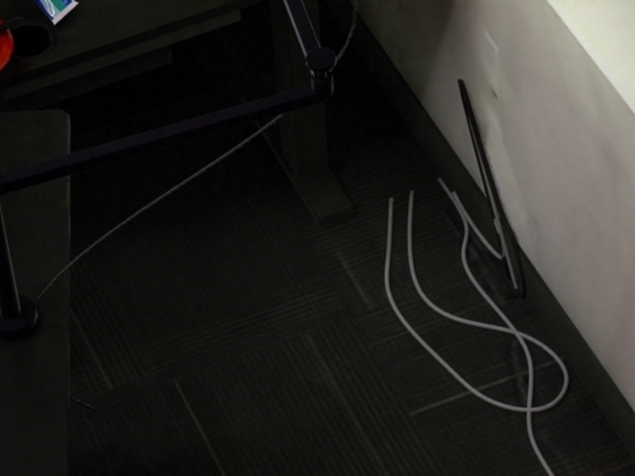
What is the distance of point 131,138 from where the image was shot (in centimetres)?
350.6

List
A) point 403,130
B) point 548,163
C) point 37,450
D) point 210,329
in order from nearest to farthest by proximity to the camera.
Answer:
point 37,450, point 548,163, point 210,329, point 403,130

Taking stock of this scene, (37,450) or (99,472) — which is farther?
(99,472)

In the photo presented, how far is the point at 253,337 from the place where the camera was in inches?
190.32

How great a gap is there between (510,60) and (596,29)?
325 millimetres

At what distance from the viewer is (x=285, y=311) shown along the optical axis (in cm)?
487.2

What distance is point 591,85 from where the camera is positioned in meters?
4.24

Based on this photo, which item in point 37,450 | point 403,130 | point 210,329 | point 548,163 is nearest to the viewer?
point 37,450

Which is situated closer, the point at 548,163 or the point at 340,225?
the point at 548,163

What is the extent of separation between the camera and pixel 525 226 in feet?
15.64

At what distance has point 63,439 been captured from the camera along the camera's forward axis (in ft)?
11.57

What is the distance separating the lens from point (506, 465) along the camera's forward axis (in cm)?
462.4

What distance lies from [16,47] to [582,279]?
103.3cm

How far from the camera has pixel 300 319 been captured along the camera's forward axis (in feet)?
15.94

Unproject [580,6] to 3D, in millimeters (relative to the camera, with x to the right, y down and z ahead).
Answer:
(415, -366, 4276)

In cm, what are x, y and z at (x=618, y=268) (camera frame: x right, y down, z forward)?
(48.9, 4.9, 441.0)

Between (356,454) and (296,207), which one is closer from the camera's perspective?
(356,454)

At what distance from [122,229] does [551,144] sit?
3.026ft

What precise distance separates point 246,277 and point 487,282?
0.44 metres

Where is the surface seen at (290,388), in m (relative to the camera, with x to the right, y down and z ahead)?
(-0.047, 0.265, 4.752)

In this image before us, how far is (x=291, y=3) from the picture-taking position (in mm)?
3623

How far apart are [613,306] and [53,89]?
3.248 feet

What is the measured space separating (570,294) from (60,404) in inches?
53.27
